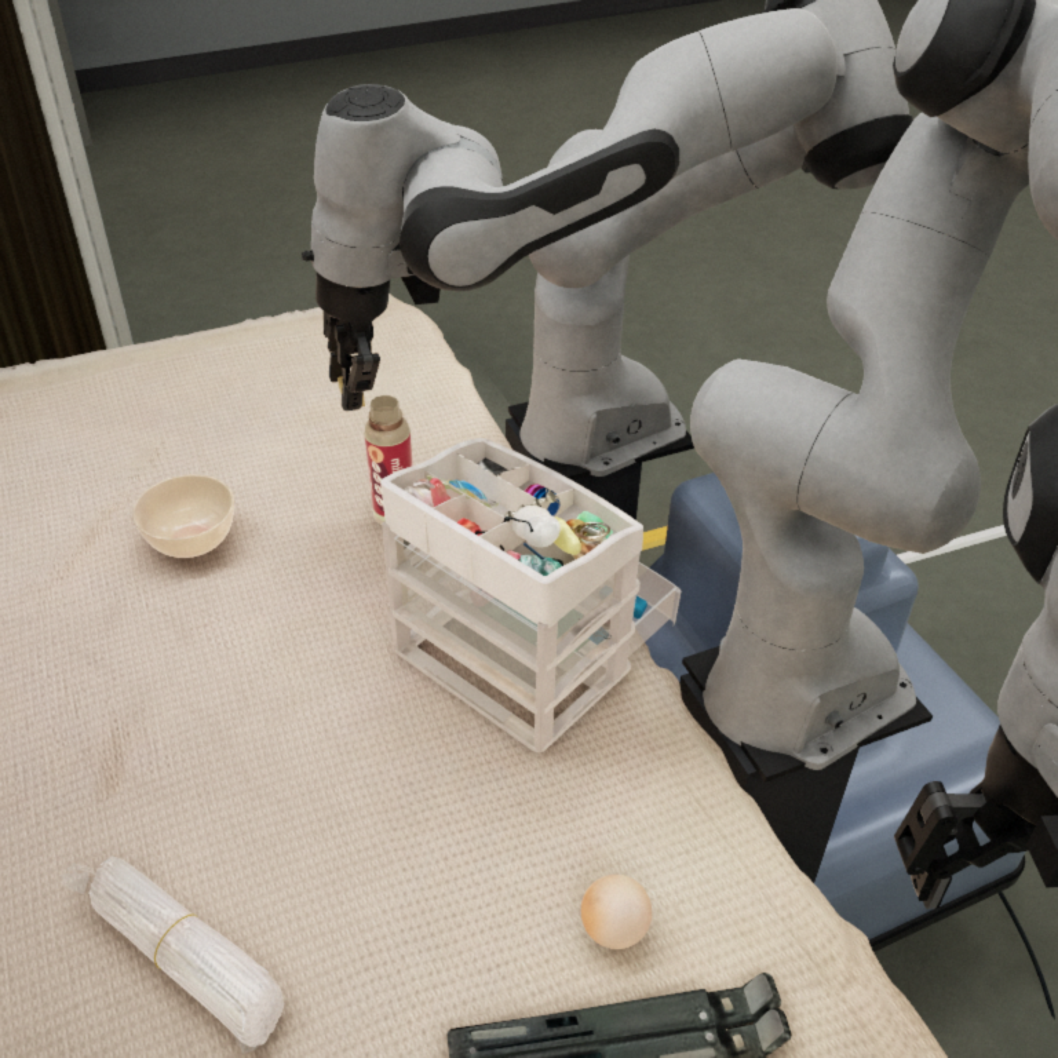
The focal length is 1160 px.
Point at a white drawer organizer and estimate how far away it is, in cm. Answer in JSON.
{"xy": [520, 638], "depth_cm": 109.0}
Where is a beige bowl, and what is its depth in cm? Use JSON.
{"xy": [174, 514], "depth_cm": 141.0}
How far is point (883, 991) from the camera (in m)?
0.990
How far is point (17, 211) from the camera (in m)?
1.842
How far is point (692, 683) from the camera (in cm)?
124.4
